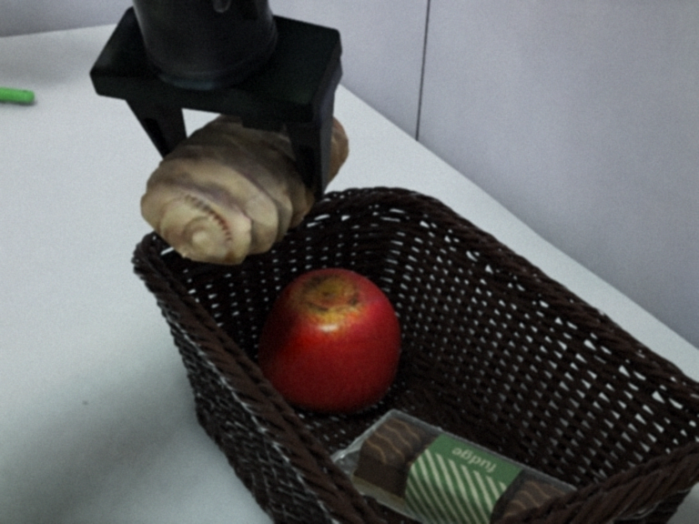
1. Where along the depth axis is the red fruit at <324, 367>, counting from the camera?
Roughly 596 millimeters from the viewpoint.
2. the depth at the surface at <618, 331>?
It's roughly 558 millimeters from the lens.
3. Between the surface at <409, 374> and the surface at <298, 452>, which is nearer the lens?
Should be the surface at <298, 452>.
4. Is it the surface at <322, 372> or the surface at <285, 449> that's farther from the camera?
Looks like the surface at <322, 372>.
5. Which has more distance from the camera: the surface at <182, 241> or the surface at <507, 203>?
Farther: the surface at <507, 203>
6. The red fruit at <324, 367> and the surface at <298, 452>: distance?
About 145 millimeters.
